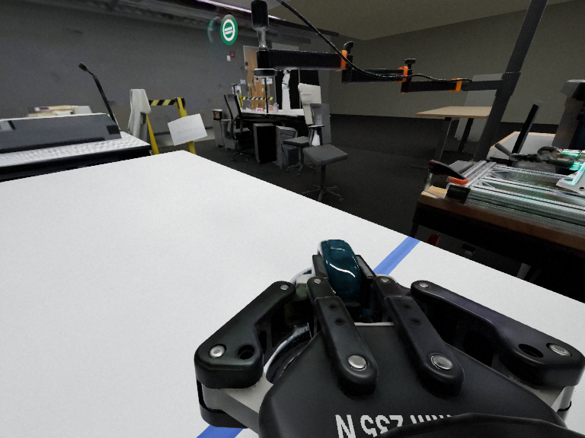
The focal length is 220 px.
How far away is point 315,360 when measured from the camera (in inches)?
2.99

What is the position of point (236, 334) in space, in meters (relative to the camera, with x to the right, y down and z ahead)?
(-0.021, 0.044, 0.084)

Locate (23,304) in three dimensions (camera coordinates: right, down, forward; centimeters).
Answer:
(-40.5, 12.9, 33.5)

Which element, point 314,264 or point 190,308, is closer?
point 314,264

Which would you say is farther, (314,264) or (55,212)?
(55,212)

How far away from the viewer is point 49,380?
9.55 inches

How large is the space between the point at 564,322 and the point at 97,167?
145.0 cm

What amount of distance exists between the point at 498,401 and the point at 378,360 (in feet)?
0.10

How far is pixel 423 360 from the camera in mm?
68

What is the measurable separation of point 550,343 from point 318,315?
0.270ft

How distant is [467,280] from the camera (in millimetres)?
348

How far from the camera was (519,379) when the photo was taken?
2.95 inches

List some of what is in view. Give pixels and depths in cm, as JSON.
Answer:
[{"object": "dark grey chair", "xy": [320, 156], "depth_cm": 202.5}]

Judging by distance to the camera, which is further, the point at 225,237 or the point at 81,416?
the point at 225,237

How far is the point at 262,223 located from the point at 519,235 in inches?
21.53

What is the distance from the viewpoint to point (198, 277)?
37.4cm

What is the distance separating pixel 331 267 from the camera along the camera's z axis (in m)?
0.15

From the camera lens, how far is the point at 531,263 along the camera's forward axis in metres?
0.46
